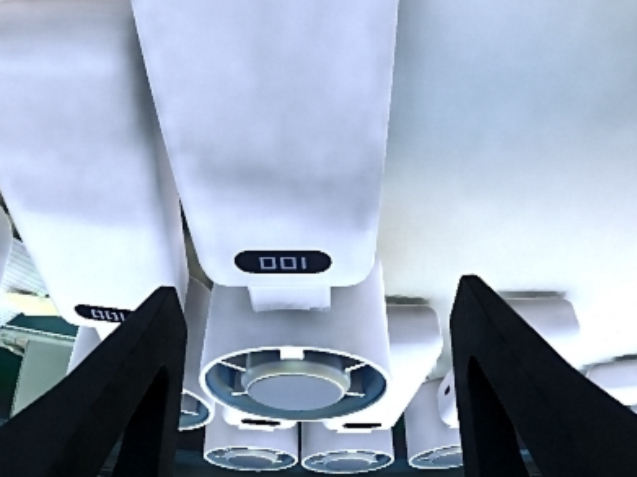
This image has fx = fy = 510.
Need the left-right offset of pixel x=329, y=35 wrt the fingertips. Measure in mm. Number only. Positive means right.
+2

How far must the end effector move forward until its tips are level with pixel x=329, y=35? Measure in mm. Number only.
6

Would moving the gripper 34 mm in its pointing direction leave it still before pixel x=48, y=191? Return a boolean.
False

In which direction and by how much should the end effector translate sideways to align with pixel x=48, y=191? Measure in mm. Number only. Count right as positive.
-58

